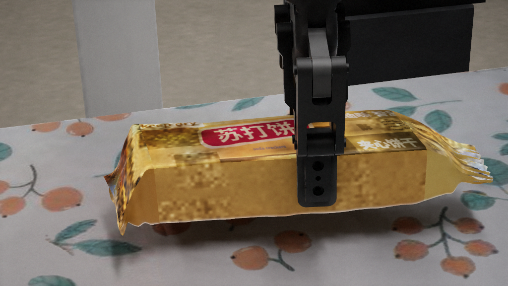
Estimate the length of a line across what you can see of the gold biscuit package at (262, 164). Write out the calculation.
Real size: about 21.7 cm
Opposite edges: (106, 181), (465, 143)
Apparent size = sqrt((465 - 106)^2 + (181 - 143)^2) = 361 px
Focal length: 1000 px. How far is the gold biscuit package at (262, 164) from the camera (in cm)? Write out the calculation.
Distance from the camera = focal length * real size / apparent size = 1000 * 21.7 / 361 = 60.1 cm
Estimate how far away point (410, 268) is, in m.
0.573
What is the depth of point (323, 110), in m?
0.504
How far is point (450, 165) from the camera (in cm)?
57.6
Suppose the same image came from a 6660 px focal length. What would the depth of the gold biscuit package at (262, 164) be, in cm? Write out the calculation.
Distance from the camera = focal length * real size / apparent size = 6660 * 21.7 / 361 = 400.3 cm
